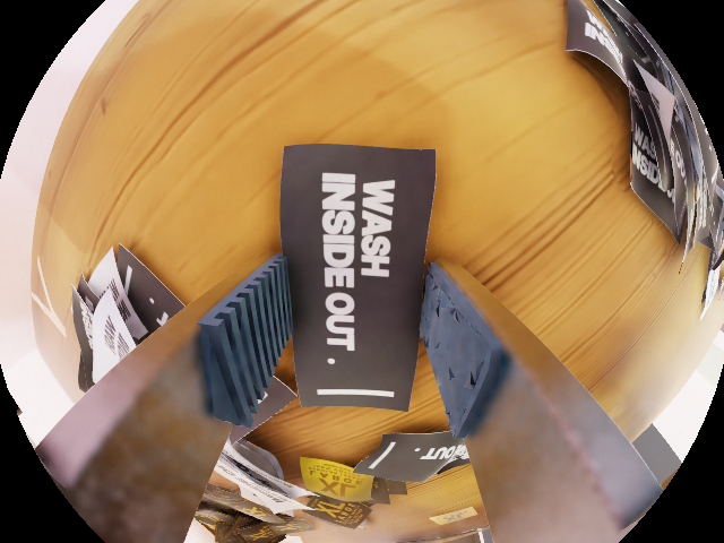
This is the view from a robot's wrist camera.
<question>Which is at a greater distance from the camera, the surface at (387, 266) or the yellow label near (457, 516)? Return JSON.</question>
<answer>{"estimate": "yellow label near (457, 516)"}</answer>
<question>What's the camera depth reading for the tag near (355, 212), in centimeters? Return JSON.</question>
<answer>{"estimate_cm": 6.5}</answer>
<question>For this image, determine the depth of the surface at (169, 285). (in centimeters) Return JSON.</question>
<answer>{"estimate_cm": 7.6}</answer>
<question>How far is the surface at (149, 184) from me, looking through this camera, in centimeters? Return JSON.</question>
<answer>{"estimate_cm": 6.4}</answer>
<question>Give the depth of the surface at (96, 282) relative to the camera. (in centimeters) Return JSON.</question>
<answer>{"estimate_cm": 7.5}</answer>
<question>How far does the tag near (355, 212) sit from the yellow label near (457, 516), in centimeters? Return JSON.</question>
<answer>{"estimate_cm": 26.3}</answer>
